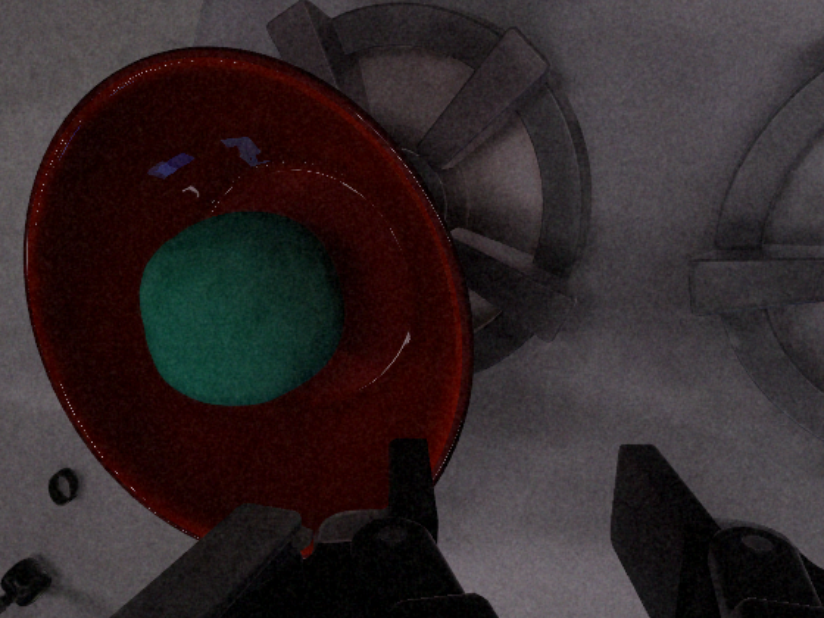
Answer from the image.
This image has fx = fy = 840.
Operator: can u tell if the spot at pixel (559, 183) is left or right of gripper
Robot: right
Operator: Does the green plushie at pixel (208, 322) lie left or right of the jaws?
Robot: left
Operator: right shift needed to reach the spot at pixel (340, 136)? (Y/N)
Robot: N
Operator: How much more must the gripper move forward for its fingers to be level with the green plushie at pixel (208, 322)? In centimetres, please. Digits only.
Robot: 8.7
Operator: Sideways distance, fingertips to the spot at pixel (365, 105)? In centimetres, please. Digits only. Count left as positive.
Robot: +3.2
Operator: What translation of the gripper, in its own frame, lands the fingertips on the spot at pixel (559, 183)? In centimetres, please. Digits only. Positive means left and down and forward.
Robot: (-2.9, -4.7, +11.7)
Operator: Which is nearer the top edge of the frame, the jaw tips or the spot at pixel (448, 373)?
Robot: the spot at pixel (448, 373)
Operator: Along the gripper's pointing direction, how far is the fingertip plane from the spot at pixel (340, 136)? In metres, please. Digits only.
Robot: 0.112
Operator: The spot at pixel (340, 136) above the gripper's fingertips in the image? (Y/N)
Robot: Y
